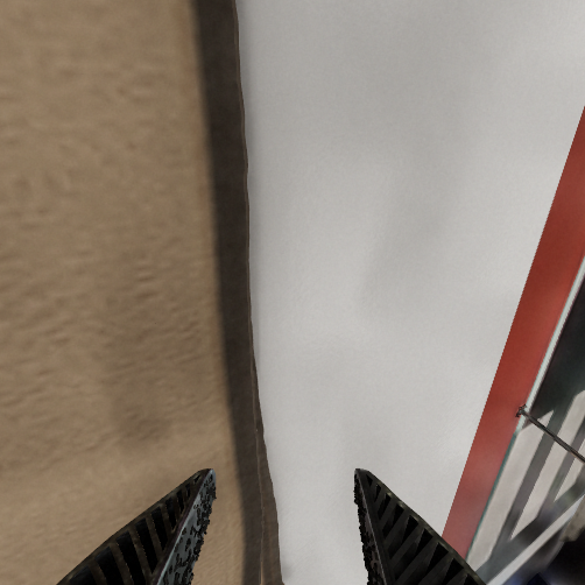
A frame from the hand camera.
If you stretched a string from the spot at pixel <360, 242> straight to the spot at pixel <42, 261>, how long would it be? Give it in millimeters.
94 millimeters

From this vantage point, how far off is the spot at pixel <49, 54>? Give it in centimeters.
5.9 centimeters

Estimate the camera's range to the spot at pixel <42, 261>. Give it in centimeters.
7.9 centimeters

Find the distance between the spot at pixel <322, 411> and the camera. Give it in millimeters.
164 millimeters

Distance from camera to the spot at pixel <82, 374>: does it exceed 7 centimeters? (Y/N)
Y

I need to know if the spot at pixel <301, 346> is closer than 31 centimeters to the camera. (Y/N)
Y

